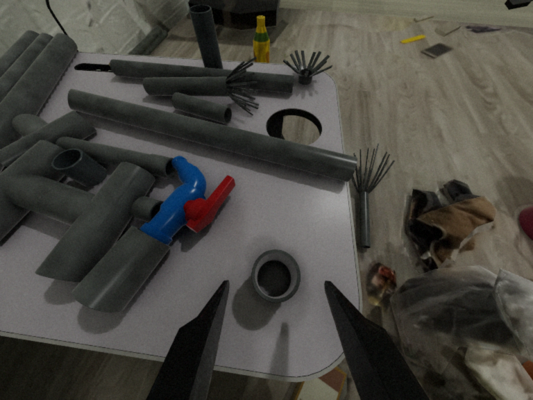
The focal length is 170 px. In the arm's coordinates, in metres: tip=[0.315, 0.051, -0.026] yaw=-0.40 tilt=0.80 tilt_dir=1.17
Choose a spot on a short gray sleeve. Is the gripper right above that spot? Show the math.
Short gray sleeve: at (295, 269)
Spot straight below the gripper: (274, 283)
Offset right in the image ≈ 0.014 m
Offset up in the image ≈ 0.008 m
Image right, in the arm's axes = (cos(yaw), sin(yaw)) = (cos(-0.40), sin(-0.40)) = (0.921, -0.389)
Image up, in the arm's axes = (-sin(yaw), cos(yaw)) = (0.389, 0.921)
Move = offset right × image right + offset up × image up = 0.014 × (0.921, -0.389) + 0.008 × (0.389, 0.921) = (0.016, 0.002) m
Target = tip + move = (0.315, 0.051) + (0.016, 0.002) = (0.331, 0.053) m
Distance to move = √(0.016² + 0.002²) = 0.016 m
Lined up (within 0.02 m)? 0.016 < 0.02, so yes
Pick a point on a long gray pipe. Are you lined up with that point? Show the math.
Long gray pipe: at (278, 151)
Spot straight below the gripper: (274, 283)
Offset right in the image ≈ 0.007 m
Offset up in the image ≈ 0.123 m
Image right, in the arm's axes = (cos(yaw), sin(yaw)) = (cos(-0.40), sin(-0.40)) = (0.921, -0.389)
Image up, in the arm's axes = (-sin(yaw), cos(yaw)) = (0.389, 0.921)
Move = offset right × image right + offset up × image up = 0.007 × (0.921, -0.389) + 0.123 × (0.389, 0.921) = (0.054, 0.111) m
Target = tip + move = (0.315, 0.051) + (0.054, 0.111) = (0.369, 0.162) m
Distance to move = √(0.054² + 0.111²) = 0.123 m
Lined up (within 0.02 m)? 0.123 ≥ 0.02, so no
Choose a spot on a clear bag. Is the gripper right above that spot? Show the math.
Clear bag: at (422, 305)
Spot straight below the gripper: (274, 283)
Offset right in the image ≈ 0.244 m
Offset up in the image ≈ -0.026 m
Image right, in the arm's axes = (cos(yaw), sin(yaw)) = (cos(-0.40), sin(-0.40)) = (0.921, -0.389)
Image up, in the arm's axes = (-sin(yaw), cos(yaw)) = (0.389, 0.921)
Move = offset right × image right + offset up × image up = 0.244 × (0.921, -0.389) + (-0.026) × (0.389, 0.921) = (0.215, -0.119) m
Target = tip + move = (0.315, 0.051) + (0.215, -0.119) = (0.530, -0.068) m
Distance to move = √(0.215² + (-0.119)²) = 0.246 m
Lined up (within 0.02 m)? 0.246 ≥ 0.02, so no
